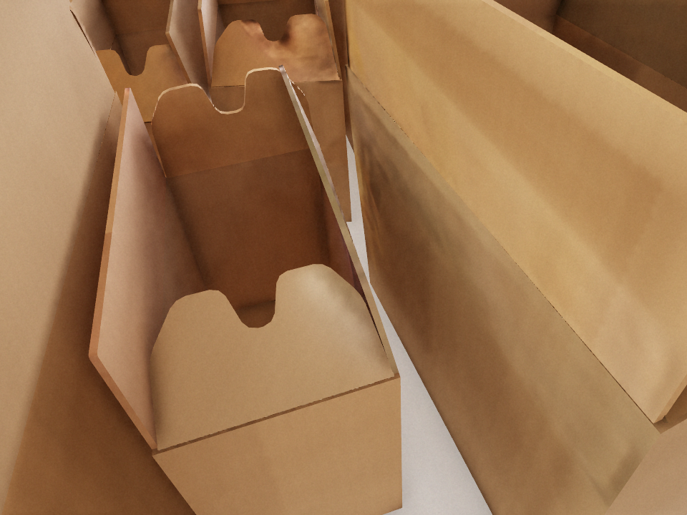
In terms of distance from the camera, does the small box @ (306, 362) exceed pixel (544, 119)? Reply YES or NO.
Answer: YES
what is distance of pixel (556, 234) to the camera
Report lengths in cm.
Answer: 13.4
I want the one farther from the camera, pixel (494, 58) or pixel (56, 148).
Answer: pixel (56, 148)
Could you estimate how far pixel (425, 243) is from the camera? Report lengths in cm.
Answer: 23.6
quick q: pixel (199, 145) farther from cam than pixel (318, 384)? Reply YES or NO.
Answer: YES
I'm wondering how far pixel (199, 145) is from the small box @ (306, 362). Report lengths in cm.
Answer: 15.0
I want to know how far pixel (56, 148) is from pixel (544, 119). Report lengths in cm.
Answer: 15.9
